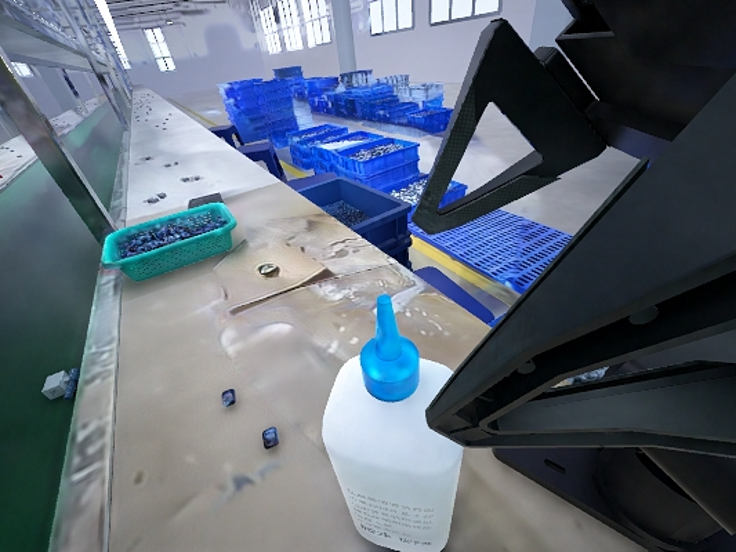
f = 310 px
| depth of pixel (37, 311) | 508 millimetres. |
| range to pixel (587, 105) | 120 millimetres. |
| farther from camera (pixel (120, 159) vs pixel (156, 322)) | Pixel (120, 159). |
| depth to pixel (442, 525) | 179 millimetres. |
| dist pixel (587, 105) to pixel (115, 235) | 723 millimetres. |
